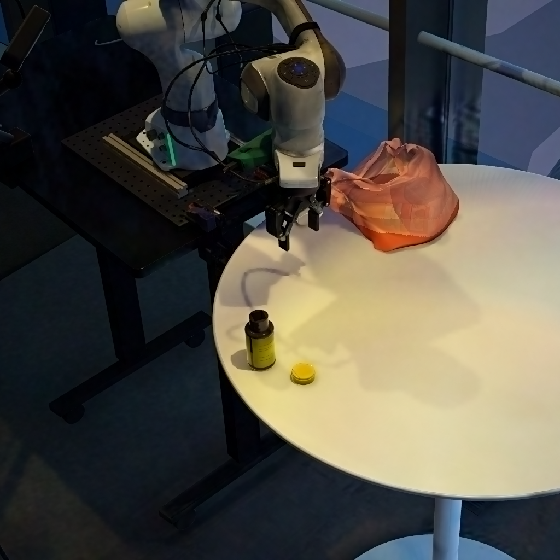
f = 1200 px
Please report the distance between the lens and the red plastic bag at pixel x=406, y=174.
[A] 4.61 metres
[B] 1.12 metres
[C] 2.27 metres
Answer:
[C] 2.27 metres
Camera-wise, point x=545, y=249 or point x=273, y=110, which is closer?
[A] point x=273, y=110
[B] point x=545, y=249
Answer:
[A] point x=273, y=110
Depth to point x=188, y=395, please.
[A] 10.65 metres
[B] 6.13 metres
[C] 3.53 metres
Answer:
[C] 3.53 metres
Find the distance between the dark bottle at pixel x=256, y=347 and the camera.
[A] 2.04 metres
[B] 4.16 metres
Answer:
[A] 2.04 metres
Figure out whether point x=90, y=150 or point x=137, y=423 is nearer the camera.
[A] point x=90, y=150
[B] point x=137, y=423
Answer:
[A] point x=90, y=150
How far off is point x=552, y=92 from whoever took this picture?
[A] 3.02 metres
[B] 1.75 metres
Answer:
[A] 3.02 metres
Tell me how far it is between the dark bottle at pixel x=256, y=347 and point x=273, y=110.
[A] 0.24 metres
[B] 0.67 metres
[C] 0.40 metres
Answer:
[C] 0.40 metres
